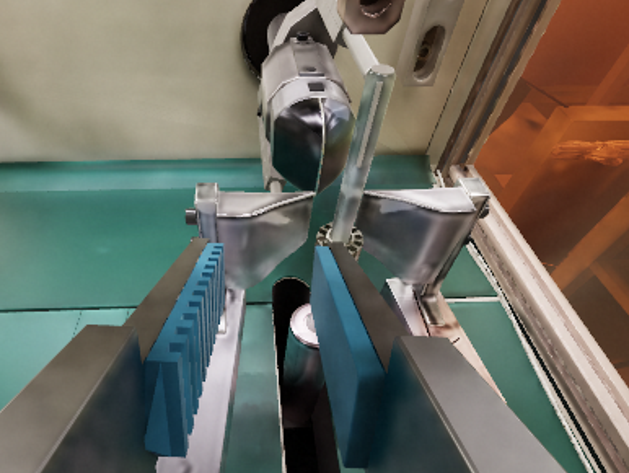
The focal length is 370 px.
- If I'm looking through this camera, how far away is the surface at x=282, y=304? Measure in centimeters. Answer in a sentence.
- Measured from the camera, the surface at x=282, y=304 is 29.9 centimeters away.
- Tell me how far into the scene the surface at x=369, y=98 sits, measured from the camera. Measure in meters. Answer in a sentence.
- The z-distance from the camera to the surface at x=369, y=98 is 0.106 meters.
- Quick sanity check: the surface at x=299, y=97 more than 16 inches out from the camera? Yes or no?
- No.
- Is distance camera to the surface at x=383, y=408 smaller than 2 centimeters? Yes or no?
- No.
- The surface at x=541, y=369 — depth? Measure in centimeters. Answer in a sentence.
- In this image, the depth of the surface at x=541, y=369 is roughly 25.1 centimeters.
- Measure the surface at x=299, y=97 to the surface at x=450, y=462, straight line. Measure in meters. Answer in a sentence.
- The actual distance between the surface at x=299, y=97 and the surface at x=450, y=462 is close to 0.177 meters.
